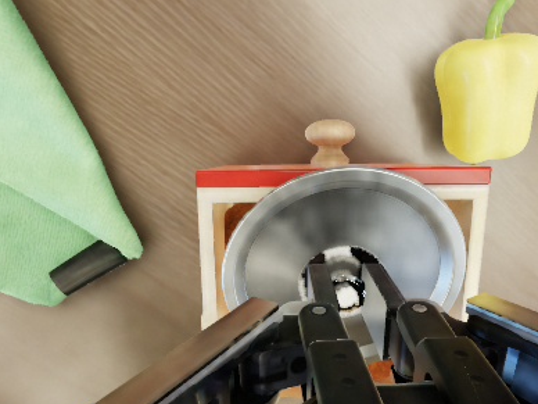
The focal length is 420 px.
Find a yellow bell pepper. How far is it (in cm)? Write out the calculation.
Pixel: (483, 121)
Edge pixels: (435, 64), (537, 88)
Size in pixels = √((537 − 435)² + (88 − 64)²) = 105 px
Real size ≈ 4.9 cm
Distance from the camera = focal length × real size / size in pixels = 420 × 4.9 / 105 = 19.6 cm
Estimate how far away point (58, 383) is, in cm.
30.1
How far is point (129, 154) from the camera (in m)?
0.247
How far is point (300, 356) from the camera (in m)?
0.121
